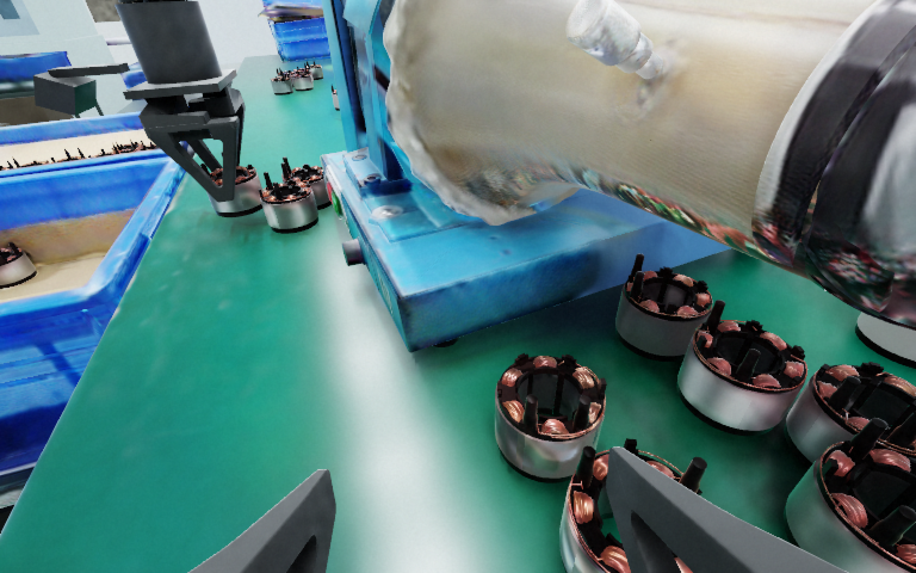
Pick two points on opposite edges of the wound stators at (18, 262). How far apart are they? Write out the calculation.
Actual span ≈ 4.9 cm
Endpoints: (18, 248), (18, 285)
Apparent span = 285 - 248 = 37 px
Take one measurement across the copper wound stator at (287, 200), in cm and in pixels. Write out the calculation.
Actual span ≈ 4.8 cm
Endpoints: (262, 206), (313, 194)
Apparent span = sqrt((313 - 262)^2 + (206 - 194)^2) = 52 px
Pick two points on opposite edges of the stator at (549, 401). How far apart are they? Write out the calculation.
Actual span ≈ 5.7 cm
Endpoints: (548, 483), (551, 357)
Apparent span = sqrt((551 - 548)^2 + (483 - 357)^2) = 126 px
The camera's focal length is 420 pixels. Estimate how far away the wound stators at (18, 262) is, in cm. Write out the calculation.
Distance from the camera = focal length * actual span / apparent span = 420 * 4.9 / 37 = 55.6 cm
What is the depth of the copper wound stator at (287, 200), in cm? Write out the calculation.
Distance from the camera = focal length * actual span / apparent span = 420 * 4.8 / 52 = 38.8 cm
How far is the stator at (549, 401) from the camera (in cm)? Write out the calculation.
Distance from the camera = focal length * actual span / apparent span = 420 * 5.7 / 126 = 19.0 cm
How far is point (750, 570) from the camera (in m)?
0.057
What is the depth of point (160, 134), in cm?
33.0
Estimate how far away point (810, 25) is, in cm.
11.3
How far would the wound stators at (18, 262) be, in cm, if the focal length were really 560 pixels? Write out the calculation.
Distance from the camera = focal length * actual span / apparent span = 560 * 4.9 / 37 = 74.2 cm
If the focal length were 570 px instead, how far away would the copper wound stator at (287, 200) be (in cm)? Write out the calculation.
Distance from the camera = focal length * actual span / apparent span = 570 * 4.8 / 52 = 52.6 cm
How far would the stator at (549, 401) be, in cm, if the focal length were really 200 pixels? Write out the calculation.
Distance from the camera = focal length * actual span / apparent span = 200 * 5.7 / 126 = 9.0 cm
